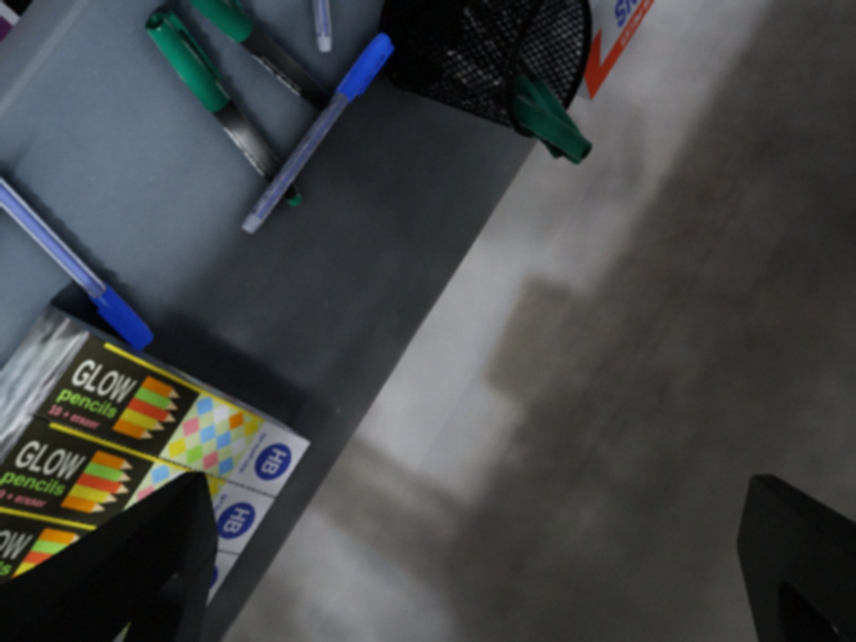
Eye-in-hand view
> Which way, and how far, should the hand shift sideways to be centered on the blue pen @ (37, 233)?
7.2 in left.
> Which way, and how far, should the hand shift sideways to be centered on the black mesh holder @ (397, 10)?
1.6 in left.
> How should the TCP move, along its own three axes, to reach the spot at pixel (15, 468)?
7.8 in left / 5.9 in down / 7.2 in forward.
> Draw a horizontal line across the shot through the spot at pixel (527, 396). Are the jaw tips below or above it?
Below.
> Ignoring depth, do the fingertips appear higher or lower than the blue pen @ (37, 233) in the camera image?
Lower.
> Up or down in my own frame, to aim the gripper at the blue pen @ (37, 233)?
Down.
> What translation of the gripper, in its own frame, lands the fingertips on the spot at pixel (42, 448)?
7.5 in left / 5.8 in down / 7.6 in forward.
